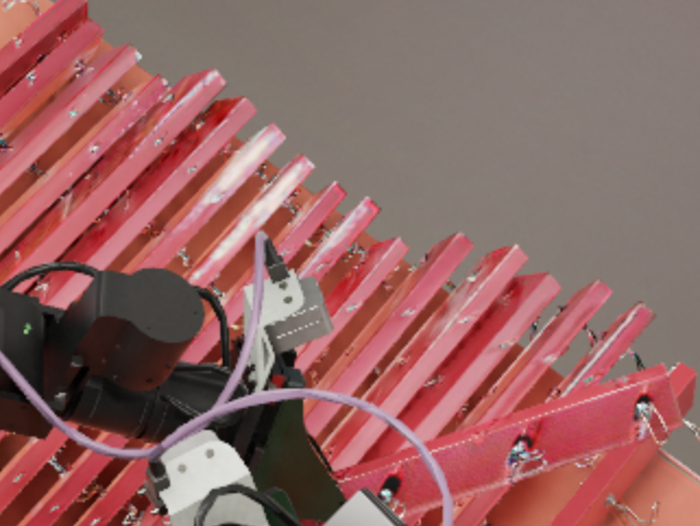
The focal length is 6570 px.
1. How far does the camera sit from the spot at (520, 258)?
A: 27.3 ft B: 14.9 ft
B
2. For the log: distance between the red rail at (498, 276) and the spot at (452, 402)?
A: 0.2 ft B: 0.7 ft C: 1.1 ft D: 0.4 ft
D
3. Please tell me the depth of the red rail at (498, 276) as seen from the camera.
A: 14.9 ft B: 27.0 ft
A
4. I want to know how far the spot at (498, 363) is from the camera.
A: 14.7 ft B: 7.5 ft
A
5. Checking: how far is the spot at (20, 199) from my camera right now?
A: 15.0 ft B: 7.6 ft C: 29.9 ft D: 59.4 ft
A
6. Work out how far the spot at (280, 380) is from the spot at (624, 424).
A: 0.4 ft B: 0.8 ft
B
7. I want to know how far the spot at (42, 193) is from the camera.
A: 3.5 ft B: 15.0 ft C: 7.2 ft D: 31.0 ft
B
